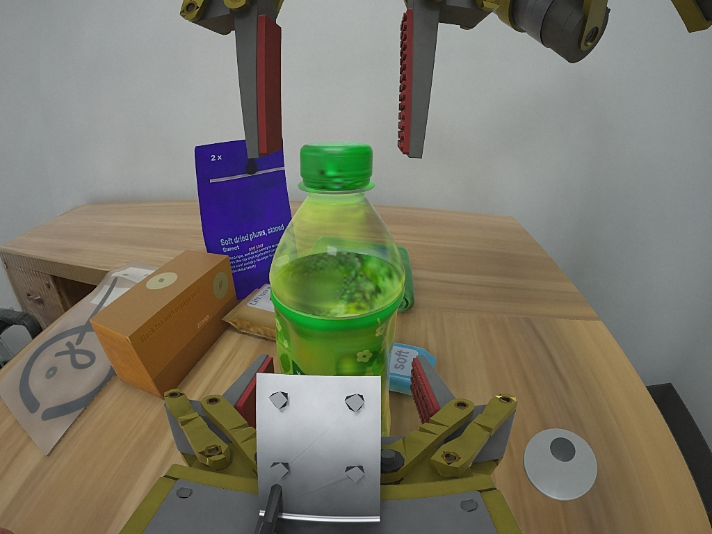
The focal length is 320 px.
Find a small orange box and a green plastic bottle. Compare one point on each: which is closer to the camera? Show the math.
Small orange box: pixel (151, 339), depth ≈ 21.1 cm
Green plastic bottle: pixel (352, 313), depth ≈ 12.2 cm
Depths: 12.2 < 21.1
Closer to the camera: green plastic bottle
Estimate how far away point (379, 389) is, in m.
0.06
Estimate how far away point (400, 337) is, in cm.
32.2
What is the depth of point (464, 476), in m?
0.08
